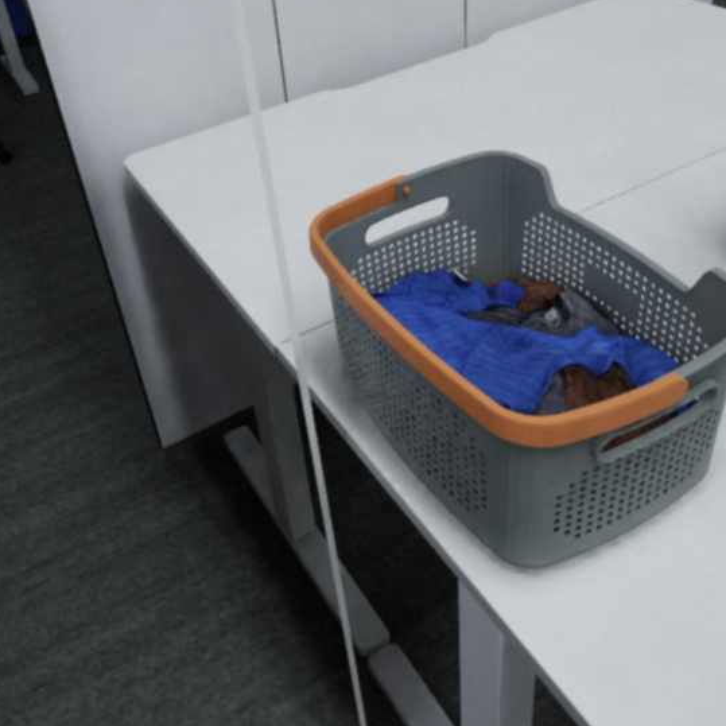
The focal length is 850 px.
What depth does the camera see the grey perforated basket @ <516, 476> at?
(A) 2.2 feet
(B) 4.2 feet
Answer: A
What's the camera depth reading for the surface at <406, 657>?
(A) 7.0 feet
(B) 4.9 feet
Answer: B
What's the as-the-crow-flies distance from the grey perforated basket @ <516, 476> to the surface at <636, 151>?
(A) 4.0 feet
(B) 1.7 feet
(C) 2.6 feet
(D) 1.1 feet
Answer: C
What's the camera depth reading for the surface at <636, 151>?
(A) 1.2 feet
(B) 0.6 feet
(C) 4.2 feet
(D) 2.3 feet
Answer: C
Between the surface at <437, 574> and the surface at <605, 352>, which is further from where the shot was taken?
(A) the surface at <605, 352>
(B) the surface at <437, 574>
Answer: B
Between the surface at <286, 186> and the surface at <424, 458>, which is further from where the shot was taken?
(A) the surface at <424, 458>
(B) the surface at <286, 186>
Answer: B
